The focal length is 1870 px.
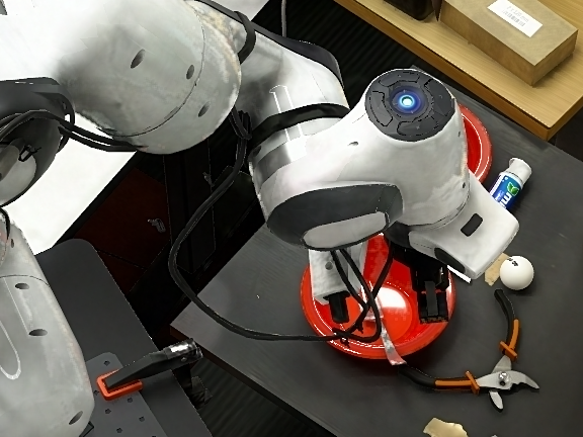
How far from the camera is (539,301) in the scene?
2.207 meters

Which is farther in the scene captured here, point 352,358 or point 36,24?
point 352,358

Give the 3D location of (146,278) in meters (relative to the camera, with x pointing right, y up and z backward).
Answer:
(-0.237, -0.098, -3.054)

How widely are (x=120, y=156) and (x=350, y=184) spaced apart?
98.4 cm

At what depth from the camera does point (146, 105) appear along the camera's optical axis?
1.287 m

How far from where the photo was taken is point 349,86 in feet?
10.902

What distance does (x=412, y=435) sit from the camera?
2105 millimetres

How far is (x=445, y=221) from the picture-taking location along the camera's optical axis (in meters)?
1.582

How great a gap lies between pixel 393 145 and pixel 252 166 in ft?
0.436

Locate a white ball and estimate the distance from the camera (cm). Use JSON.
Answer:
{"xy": [521, 277], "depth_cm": 218.7}

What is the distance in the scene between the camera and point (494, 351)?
2.168m

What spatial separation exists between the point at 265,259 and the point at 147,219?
0.948m

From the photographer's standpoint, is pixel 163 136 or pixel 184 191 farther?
pixel 184 191

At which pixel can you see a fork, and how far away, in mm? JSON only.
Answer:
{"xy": [392, 354], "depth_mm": 2090}

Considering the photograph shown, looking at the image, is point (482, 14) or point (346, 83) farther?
point (346, 83)

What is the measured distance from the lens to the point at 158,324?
300.4 centimetres

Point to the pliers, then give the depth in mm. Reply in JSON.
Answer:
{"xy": [504, 373], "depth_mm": 2134}

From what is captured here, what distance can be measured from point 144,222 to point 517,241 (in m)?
1.045

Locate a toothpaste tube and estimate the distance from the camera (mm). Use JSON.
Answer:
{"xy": [500, 191], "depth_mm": 2258}

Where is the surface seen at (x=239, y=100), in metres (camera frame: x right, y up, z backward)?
(-0.043, 0.098, -1.552)

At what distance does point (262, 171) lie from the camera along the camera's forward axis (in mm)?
1524
